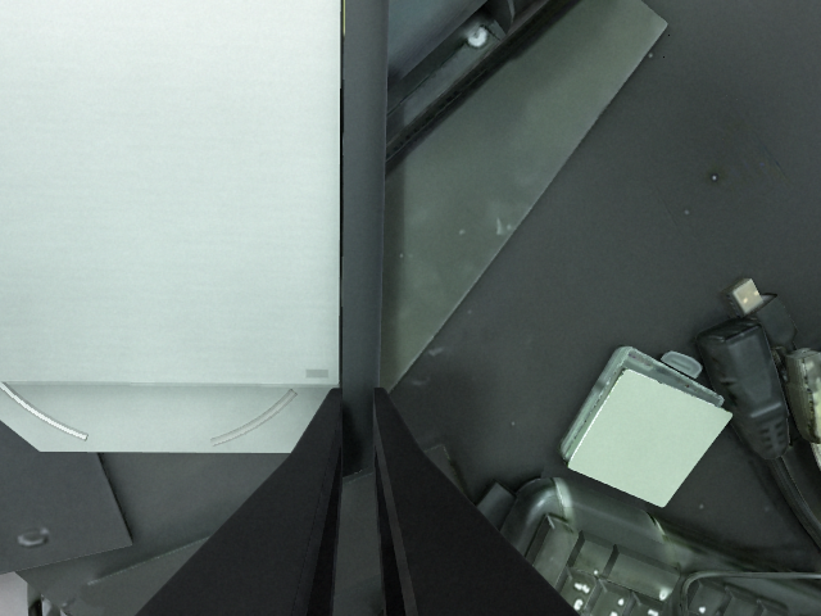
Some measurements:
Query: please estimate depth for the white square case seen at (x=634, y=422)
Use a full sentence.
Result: Looking through the camera, the white square case is about 185 mm away.
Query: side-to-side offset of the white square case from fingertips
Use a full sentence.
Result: To be in line with the white square case, the fingertips should slide 129 mm right.
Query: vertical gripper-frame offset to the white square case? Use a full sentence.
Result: To bring the jaws onto the white square case vertically in the wrist view, the gripper should travel 61 mm down.
